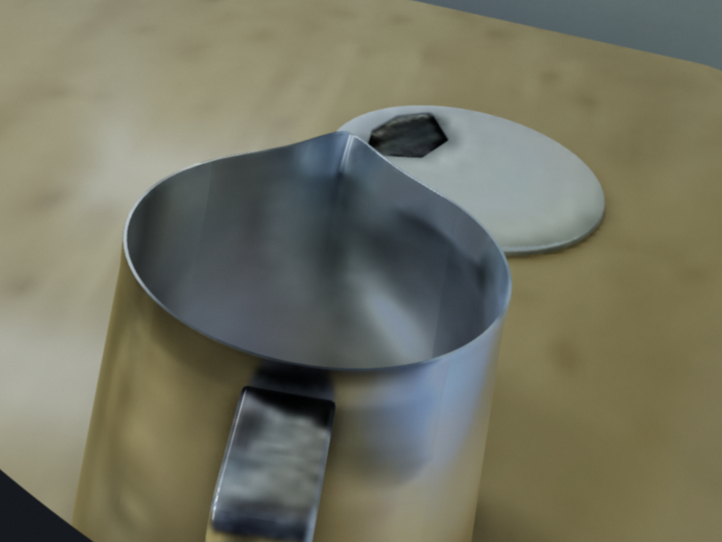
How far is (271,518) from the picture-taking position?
0.609 ft

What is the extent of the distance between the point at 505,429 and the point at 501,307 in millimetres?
101

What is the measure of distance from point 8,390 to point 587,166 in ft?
0.718

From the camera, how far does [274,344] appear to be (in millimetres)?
294

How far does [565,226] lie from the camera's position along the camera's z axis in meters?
0.417

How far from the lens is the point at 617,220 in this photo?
16.96 inches

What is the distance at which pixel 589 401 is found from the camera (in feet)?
1.144

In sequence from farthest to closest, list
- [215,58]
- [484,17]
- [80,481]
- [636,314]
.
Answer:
[484,17] → [215,58] → [636,314] → [80,481]

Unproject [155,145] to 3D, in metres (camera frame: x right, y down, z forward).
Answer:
(-0.065, -0.039, 0.424)

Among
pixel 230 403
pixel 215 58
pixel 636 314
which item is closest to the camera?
pixel 230 403

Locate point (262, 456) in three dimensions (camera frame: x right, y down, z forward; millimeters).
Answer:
(-14, 27, 194)

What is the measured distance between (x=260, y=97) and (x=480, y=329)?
226 millimetres

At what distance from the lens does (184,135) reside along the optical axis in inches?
17.00

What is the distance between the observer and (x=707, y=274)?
411mm

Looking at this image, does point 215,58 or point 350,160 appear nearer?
point 350,160

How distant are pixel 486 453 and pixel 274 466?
0.140 metres

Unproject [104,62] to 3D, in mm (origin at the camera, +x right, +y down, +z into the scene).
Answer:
(-89, -72, 466)

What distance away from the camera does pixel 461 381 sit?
22.1 cm

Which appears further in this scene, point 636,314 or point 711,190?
point 711,190

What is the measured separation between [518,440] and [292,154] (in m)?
0.106

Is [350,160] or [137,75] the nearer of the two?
[350,160]

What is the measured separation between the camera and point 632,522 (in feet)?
1.025

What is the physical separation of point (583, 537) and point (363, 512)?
0.099m
